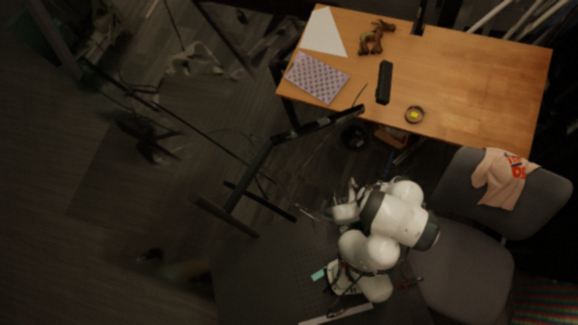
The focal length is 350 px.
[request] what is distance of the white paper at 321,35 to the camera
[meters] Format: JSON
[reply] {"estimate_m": 1.88}
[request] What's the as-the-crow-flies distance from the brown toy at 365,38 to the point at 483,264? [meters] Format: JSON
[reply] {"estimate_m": 1.26}
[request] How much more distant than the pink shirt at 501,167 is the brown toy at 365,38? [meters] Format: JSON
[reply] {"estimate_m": 0.41}
